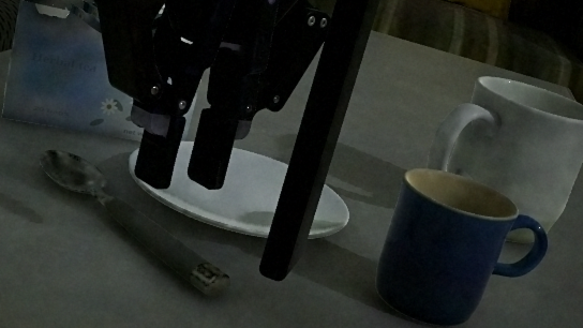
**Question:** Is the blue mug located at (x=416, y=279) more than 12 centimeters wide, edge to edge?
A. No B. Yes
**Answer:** A

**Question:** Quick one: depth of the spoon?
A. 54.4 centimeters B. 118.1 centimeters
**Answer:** A

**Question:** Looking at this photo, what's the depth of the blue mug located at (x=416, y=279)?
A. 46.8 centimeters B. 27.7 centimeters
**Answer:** A

